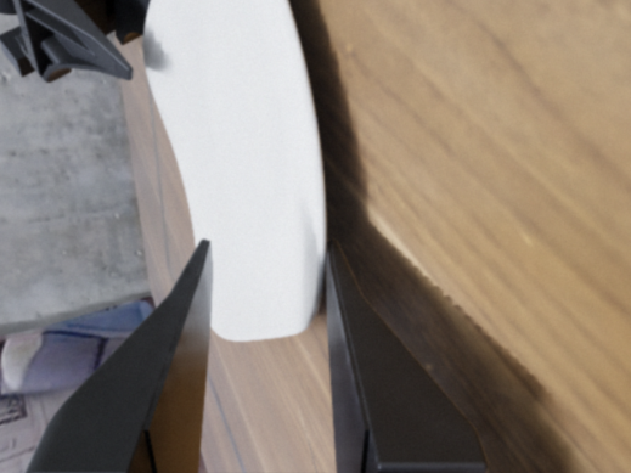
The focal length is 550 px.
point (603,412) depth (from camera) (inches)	4.3
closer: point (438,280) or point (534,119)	point (534,119)
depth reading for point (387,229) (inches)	6.6
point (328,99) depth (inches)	7.2
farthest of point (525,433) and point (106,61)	point (106,61)
